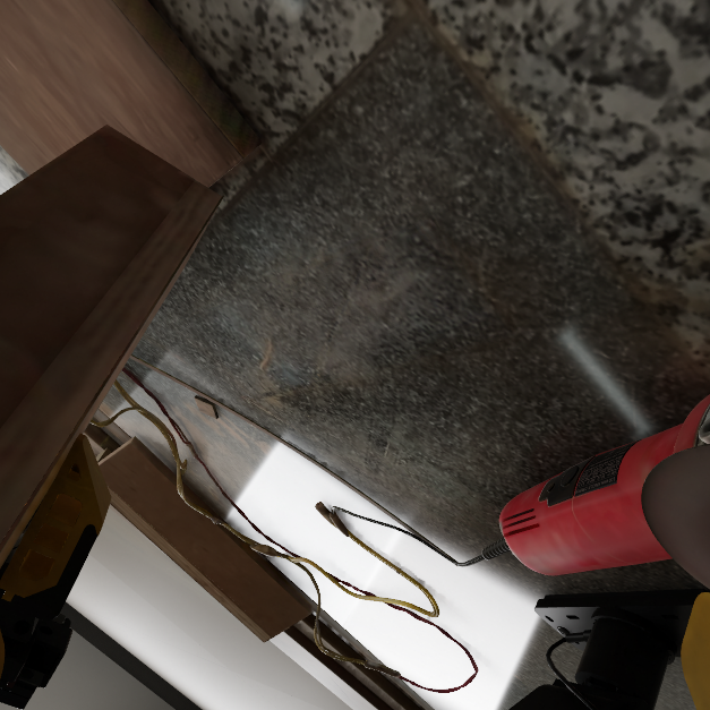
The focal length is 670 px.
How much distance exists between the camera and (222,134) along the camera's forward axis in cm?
40.4

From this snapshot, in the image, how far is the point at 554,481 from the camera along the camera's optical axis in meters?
0.464

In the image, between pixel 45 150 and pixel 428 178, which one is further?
pixel 45 150

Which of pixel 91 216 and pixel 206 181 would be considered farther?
pixel 206 181

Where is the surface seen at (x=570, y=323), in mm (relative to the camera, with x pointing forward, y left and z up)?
(392, -125, 18)

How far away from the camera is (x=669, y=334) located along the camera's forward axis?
1.179 ft

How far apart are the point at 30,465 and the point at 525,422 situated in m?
0.349

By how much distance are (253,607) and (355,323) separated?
2.554 feet

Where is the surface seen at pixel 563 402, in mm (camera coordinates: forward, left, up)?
(444, -138, -31)

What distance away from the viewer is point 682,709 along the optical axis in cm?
67.5

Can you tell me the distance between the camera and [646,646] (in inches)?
21.35

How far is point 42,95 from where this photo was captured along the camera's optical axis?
0.480m

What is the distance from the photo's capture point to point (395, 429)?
1.931 feet

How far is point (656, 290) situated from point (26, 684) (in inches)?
13.24

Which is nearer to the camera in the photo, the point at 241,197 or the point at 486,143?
the point at 486,143

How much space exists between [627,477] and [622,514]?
0.076 ft

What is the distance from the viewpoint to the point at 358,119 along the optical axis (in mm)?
370
